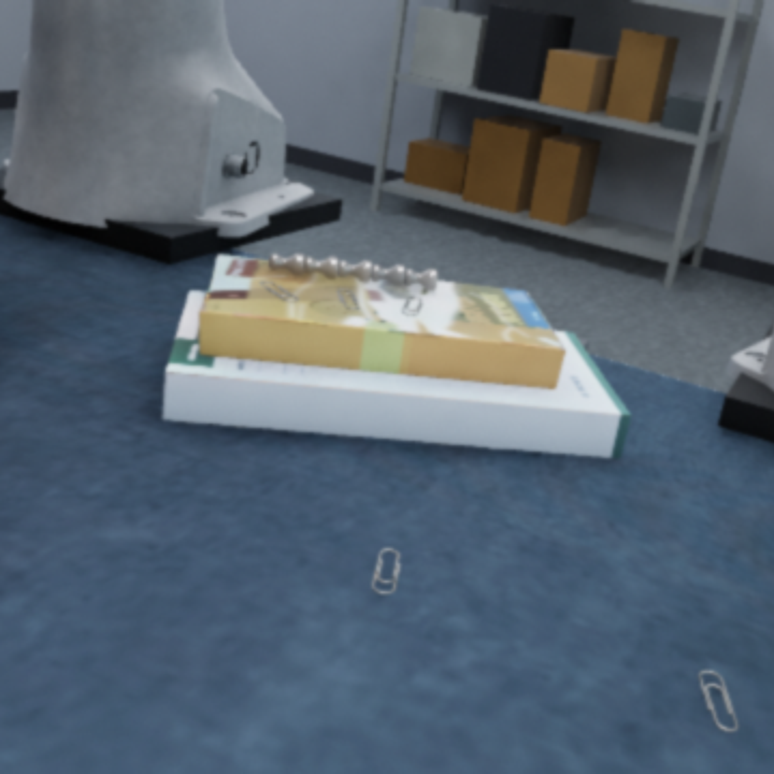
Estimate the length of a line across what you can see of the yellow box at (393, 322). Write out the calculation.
Real size ≈ 15.6 cm
Endpoints: (202, 304), (558, 338)
Size in pixels = √((558 − 202)² + (338 − 304)²) = 358 px
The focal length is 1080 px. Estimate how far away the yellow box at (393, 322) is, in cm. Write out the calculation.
Depth = focal length × real size / size in pixels = 1080 × 15.6 / 358 = 47.1 cm
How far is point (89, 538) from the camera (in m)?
0.348
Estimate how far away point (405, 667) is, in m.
0.312
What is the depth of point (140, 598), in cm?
32.2
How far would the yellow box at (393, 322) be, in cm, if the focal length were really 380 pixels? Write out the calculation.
Depth = focal length × real size / size in pixels = 380 × 15.6 / 358 = 16.6 cm
